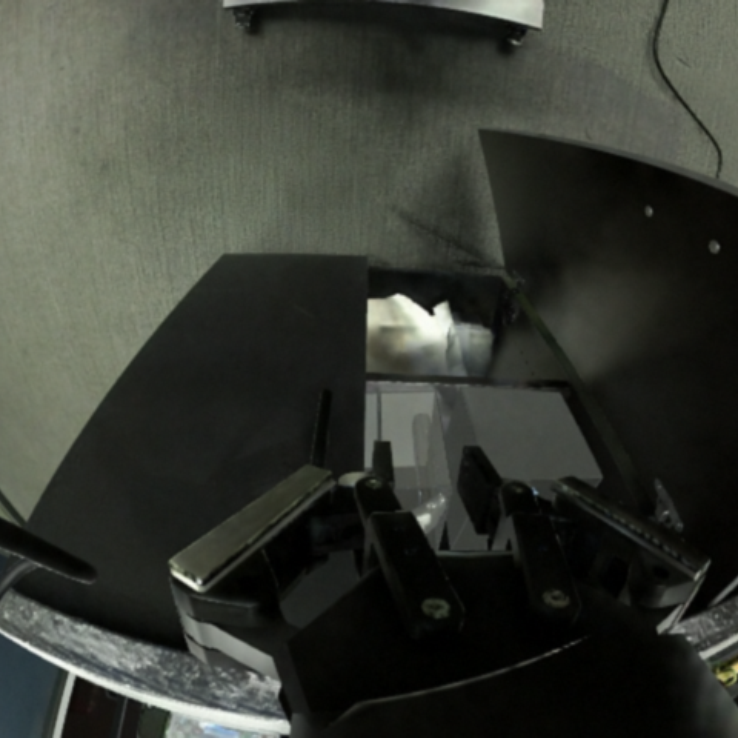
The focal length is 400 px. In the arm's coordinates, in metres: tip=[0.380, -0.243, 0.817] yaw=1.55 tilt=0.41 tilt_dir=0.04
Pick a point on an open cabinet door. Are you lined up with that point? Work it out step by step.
Open cabinet door: at (704, 285)
Where the gripper would land: (381, 180)
Offset right in the picture ≈ 0.189 m
Offset up in the picture ≈ 0.079 m, ignoring height (the point only appears below the landing spot because of the viewpoint)
Picture right, in the arm's axes = (cos(yaw), sin(yaw)) = (cos(1.55), sin(1.55)) = (0.021, 1.000)
Picture up, in the arm's axes = (-sin(yaw), cos(yaw)) = (-1.000, 0.021)
Move = offset right × picture right + offset up × picture up = 0.189 × (0.021, 1.000) + 0.079 × (-1.000, 0.021) = (-0.075, 0.191) m
New position = tip + move = (0.380, -0.243) + (-0.075, 0.191) = (0.305, -0.052) m
Length of the move = √((-0.075)² + 0.191²) = 0.205 m
Lined up (within 0.02 m)? 0.205 ≥ 0.02, so no
